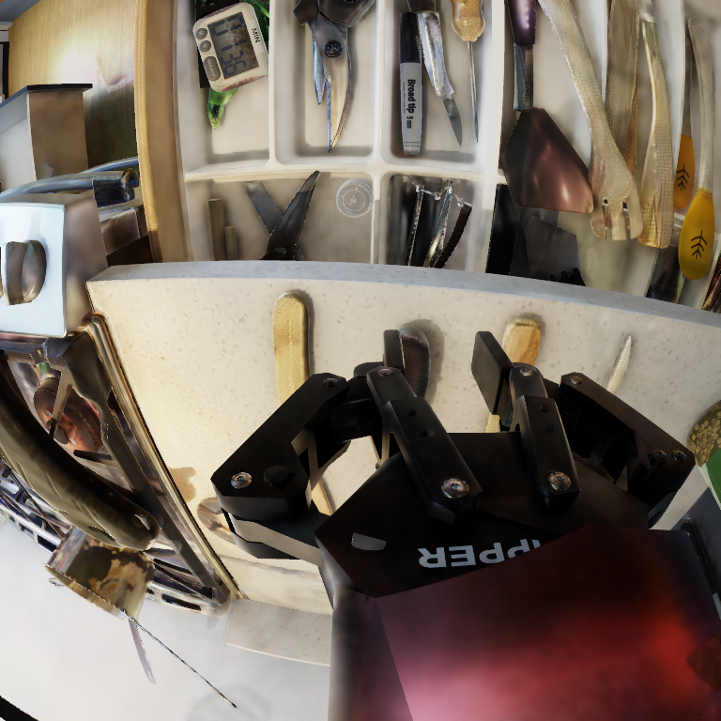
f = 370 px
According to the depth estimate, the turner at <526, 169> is 25.8 centimetres from the camera.
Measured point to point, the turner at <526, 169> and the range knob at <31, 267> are 41.4 centimetres apart.
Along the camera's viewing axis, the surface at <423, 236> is 34.0 centimetres out.
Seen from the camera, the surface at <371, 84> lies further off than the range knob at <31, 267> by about 6.2 centimetres.
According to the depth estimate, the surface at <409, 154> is 29.1 centimetres from the camera.
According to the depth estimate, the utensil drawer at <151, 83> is 21.4 centimetres from the camera.
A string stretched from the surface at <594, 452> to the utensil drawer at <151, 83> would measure 38.6 centimetres.
